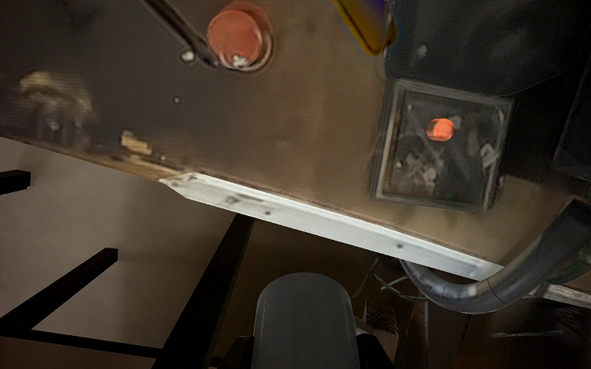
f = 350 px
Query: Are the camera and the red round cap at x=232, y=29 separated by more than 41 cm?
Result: no
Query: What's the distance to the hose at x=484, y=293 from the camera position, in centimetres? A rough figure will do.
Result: 22
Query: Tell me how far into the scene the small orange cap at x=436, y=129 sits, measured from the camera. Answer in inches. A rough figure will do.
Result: 8
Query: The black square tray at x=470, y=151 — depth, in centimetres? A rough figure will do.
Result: 22
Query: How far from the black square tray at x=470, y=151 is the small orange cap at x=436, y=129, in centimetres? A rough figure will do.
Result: 3
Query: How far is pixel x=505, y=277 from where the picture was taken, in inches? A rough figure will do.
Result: 8
